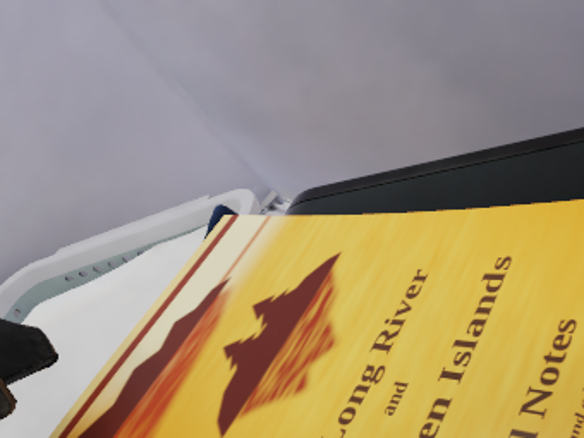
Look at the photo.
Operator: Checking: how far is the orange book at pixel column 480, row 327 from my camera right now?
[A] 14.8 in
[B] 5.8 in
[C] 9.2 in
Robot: B
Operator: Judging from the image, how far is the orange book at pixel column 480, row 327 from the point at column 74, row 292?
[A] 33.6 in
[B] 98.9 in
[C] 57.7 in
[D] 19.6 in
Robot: D
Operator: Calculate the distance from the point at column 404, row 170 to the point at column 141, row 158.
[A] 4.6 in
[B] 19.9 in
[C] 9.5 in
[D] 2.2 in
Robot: B
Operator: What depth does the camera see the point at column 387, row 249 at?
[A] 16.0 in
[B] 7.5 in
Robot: B
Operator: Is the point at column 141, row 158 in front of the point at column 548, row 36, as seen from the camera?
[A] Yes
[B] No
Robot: B
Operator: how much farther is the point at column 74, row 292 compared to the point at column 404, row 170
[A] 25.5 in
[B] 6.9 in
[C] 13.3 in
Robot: C
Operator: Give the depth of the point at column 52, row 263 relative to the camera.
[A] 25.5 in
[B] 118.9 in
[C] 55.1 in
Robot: A
